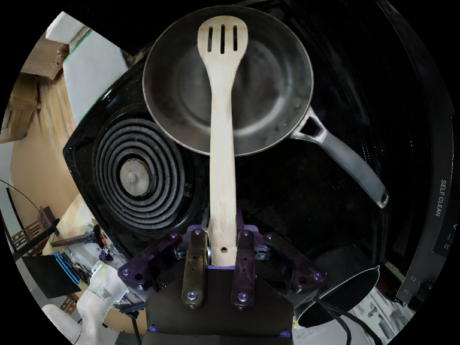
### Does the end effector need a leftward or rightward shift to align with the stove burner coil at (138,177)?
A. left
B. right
A. left

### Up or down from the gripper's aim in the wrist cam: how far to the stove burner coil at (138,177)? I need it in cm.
up by 1.4 cm

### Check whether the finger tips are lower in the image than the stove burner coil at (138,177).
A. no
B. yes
B. yes

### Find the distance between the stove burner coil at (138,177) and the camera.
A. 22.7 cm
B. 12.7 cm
A. 22.7 cm

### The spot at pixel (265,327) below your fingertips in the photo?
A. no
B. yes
B. yes

